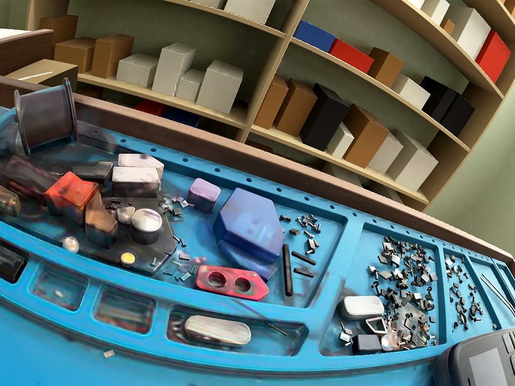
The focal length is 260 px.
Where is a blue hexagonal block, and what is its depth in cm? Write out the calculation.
Position in the image: (245, 218)
Endpoints: (218, 211), (285, 237)
Span in pixels = sqrt((285 - 218)^2 + (237 - 211)^2) = 72 px
True span: about 2.5 cm
Depth = focal length * true span / span in pixels = 260 * 2.5 / 72 = 9.0 cm
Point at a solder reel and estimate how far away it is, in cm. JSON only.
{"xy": [36, 128], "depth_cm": 7.2}
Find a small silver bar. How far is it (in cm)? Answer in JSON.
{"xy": [222, 330], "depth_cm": 6.3}
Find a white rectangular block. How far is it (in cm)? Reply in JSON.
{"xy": [126, 178], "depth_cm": 8.2}
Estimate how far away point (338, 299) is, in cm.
8.4
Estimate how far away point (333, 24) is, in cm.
99.8
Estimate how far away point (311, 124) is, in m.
1.07
